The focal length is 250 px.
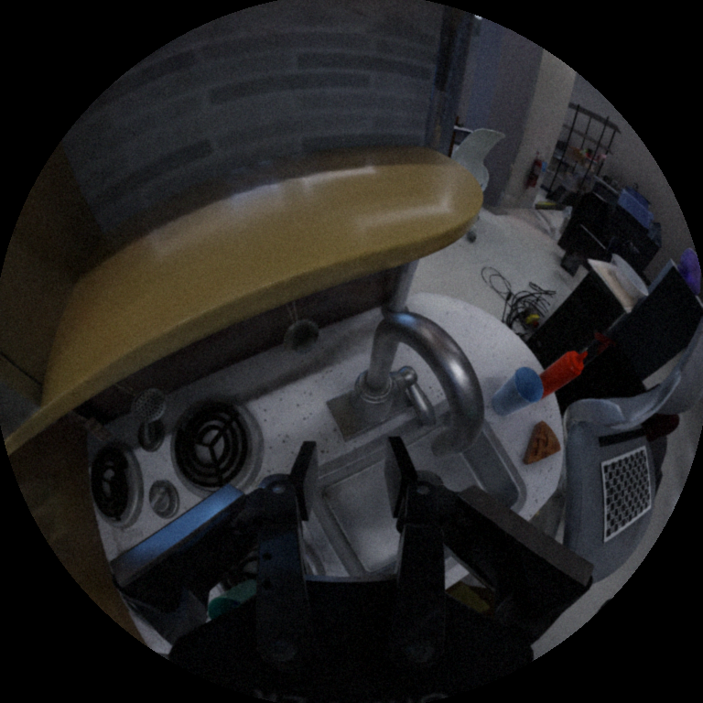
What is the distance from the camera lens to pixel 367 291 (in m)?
0.339

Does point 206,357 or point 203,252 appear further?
point 206,357

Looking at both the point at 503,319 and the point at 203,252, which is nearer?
the point at 203,252

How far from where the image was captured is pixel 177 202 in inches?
3.82

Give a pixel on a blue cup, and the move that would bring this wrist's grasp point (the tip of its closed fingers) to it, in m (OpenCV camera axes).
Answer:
(513, 395), offset (0.189, -0.005, 0.121)

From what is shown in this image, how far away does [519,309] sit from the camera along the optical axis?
1.159 metres

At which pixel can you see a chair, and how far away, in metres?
[586, 444], 0.356 metres

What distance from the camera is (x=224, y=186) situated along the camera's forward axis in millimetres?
101

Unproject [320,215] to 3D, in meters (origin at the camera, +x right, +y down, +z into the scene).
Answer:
(-0.011, -0.047, 0.076)

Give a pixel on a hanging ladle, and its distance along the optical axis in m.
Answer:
[297, 344], 0.253 m

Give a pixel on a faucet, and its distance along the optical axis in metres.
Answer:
(399, 328), 0.130 metres

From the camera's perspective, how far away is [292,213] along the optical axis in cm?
7.7

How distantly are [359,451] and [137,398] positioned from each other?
0.257m

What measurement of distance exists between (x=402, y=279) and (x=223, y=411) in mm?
276

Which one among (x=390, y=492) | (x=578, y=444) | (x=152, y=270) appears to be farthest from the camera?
(x=578, y=444)

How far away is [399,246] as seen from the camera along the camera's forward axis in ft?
0.223

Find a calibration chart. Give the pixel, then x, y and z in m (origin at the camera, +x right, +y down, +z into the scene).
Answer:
(606,464), at (0.598, 0.265, 0.311)

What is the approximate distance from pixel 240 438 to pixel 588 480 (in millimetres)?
671

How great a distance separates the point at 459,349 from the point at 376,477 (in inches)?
10.48

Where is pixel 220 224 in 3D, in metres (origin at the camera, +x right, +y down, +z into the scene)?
(-0.050, -0.048, 0.076)

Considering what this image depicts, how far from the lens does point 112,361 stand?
1.79 inches

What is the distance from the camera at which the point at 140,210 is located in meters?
0.102
